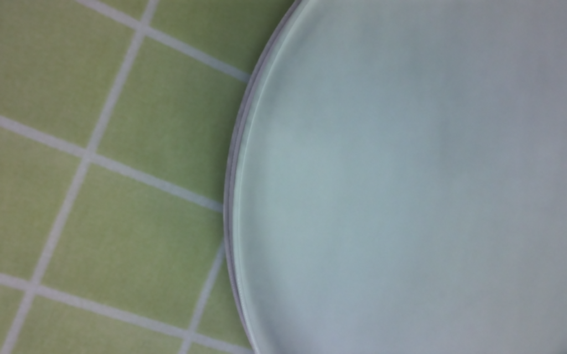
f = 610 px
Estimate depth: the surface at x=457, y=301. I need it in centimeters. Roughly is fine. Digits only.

20

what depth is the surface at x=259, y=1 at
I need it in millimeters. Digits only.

184

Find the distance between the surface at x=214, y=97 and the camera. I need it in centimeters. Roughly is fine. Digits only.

18

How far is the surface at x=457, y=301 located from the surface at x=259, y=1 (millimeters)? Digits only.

117

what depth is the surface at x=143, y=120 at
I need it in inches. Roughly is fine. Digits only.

7

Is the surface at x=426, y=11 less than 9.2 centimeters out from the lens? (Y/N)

N

